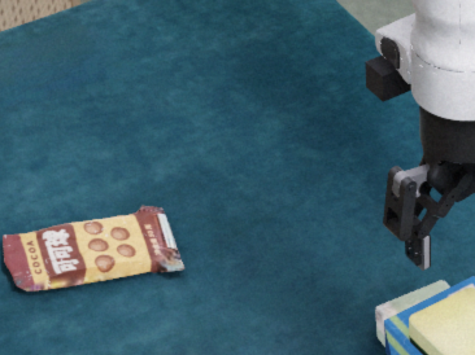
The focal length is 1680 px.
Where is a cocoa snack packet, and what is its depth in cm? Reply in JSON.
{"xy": [110, 240], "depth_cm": 170.8}
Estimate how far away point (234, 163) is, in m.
1.824
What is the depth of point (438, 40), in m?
1.257
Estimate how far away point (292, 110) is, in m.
1.890
